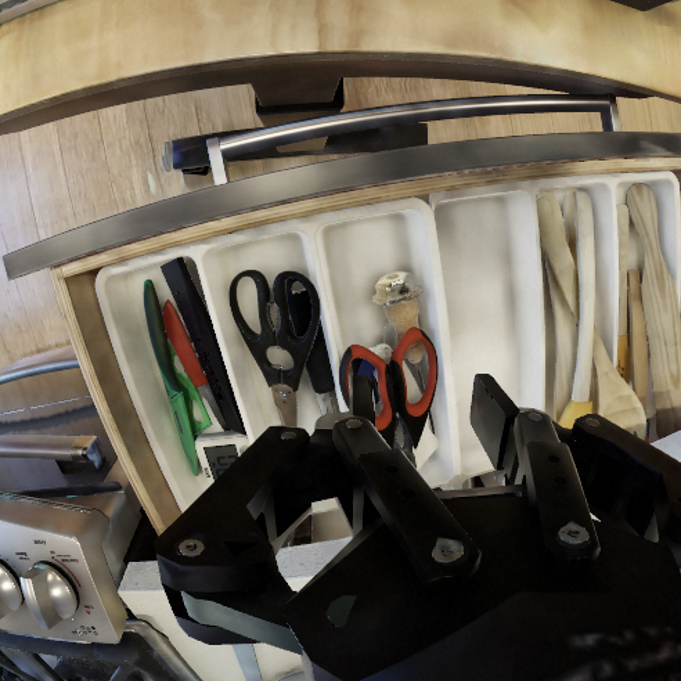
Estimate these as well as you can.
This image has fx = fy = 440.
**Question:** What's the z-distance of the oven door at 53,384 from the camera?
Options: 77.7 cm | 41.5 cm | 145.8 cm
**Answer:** 77.7 cm

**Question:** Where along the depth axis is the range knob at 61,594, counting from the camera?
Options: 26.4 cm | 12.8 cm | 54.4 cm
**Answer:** 26.4 cm

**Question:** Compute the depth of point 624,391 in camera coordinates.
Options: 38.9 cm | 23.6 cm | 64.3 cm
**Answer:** 38.9 cm

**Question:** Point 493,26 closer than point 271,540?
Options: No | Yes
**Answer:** No

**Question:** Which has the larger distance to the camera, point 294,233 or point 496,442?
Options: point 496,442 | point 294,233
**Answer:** point 294,233

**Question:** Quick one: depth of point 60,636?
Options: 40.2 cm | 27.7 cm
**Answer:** 27.7 cm

